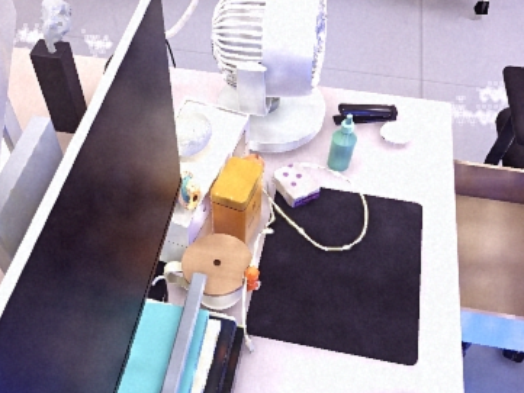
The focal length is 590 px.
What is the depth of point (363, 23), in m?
2.570
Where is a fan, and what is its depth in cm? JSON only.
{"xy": [295, 47], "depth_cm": 88.9}
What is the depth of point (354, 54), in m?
2.440
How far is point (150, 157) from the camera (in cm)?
61.9
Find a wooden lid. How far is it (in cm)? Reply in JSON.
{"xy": [228, 271], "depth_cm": 82.8}
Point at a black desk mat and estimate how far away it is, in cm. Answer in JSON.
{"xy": [341, 308], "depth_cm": 87.9}
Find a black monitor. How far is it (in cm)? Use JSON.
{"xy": [42, 342], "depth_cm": 41.2}
